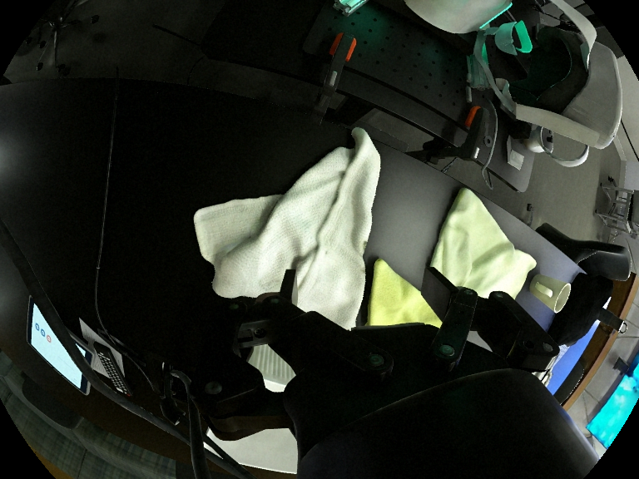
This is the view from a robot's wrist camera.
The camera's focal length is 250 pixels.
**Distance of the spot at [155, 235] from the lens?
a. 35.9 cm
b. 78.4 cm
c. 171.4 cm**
a. 35.9 cm

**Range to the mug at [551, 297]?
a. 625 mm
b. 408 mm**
b. 408 mm

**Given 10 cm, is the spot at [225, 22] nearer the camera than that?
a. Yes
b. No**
b. No

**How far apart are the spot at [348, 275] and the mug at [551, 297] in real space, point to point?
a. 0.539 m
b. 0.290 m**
a. 0.539 m

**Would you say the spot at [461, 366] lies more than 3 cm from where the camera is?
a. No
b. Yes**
b. Yes

